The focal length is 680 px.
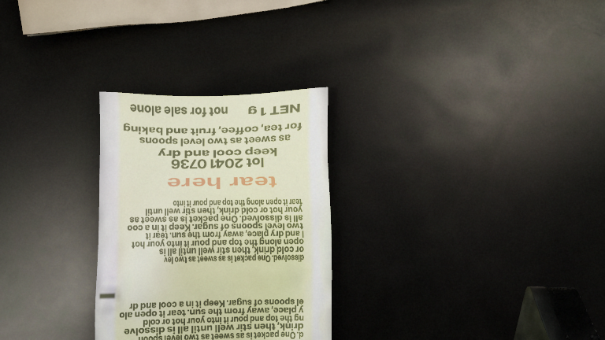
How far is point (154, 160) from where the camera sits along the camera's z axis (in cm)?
16.5

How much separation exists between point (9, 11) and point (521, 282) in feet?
0.475

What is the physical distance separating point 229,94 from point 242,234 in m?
0.035

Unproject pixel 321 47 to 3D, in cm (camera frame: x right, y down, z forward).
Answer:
(0.5, -3.1, 17.1)

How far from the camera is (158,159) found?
16.5 centimetres

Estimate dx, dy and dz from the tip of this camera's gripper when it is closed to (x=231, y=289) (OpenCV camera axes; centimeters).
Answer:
(-0.9, 0.9, 4.4)

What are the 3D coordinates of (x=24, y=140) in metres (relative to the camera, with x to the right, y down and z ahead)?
(-0.069, -0.007, 0.168)

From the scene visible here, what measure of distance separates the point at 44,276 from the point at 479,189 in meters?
0.109

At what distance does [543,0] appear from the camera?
173 millimetres

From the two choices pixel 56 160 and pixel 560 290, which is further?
pixel 56 160

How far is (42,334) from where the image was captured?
16.4 cm

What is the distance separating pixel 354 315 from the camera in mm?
166

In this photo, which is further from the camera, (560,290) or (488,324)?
(488,324)

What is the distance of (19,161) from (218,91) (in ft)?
0.171

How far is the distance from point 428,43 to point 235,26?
0.161 ft

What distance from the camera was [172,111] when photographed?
166mm

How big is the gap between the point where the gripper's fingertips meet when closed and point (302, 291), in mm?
46

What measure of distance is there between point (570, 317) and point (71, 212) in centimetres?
11.9

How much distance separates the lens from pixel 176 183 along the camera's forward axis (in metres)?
0.164

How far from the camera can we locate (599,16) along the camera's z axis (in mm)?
173

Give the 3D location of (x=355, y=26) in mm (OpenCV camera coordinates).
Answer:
(13, -36, 172)

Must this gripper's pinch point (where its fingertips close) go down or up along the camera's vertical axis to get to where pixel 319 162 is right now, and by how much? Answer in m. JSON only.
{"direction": "up", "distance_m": 0.021}

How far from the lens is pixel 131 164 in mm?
165

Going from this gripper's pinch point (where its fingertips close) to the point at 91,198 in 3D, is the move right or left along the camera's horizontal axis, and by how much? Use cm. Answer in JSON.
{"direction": "left", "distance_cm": 4.4}

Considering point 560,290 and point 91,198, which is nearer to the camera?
point 560,290
